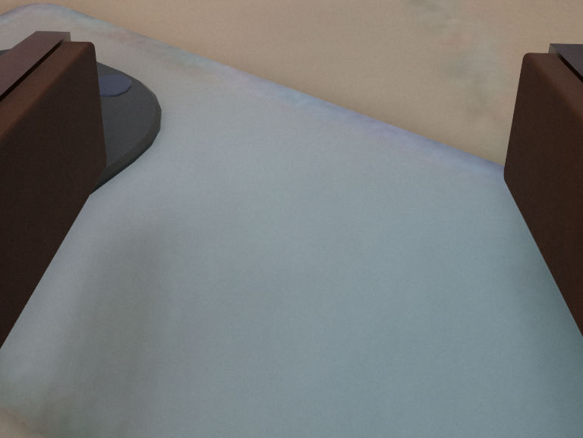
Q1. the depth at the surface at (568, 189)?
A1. 6.7 centimetres

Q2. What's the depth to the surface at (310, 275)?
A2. 9.6 centimetres

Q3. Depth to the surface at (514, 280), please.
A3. 9.6 centimetres

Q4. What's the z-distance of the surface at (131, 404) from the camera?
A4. 8.1 centimetres

